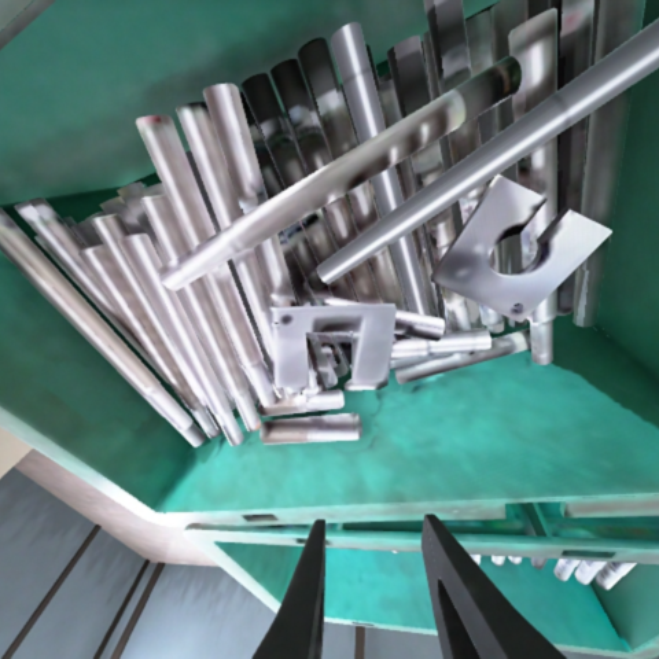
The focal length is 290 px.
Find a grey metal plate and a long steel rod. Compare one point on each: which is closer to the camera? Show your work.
Grey metal plate: pixel (379, 341), depth ~ 13.5 cm
Long steel rod: pixel (529, 128), depth ~ 8.9 cm
Compare the depths: 8.9 < 13.5
Closer: long steel rod
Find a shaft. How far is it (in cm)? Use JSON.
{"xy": [218, 343], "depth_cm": 14.0}
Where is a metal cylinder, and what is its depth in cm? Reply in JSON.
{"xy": [404, 324], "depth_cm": 13.6}
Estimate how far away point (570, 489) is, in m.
0.114
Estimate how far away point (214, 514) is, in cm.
16.6
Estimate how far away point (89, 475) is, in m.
0.157
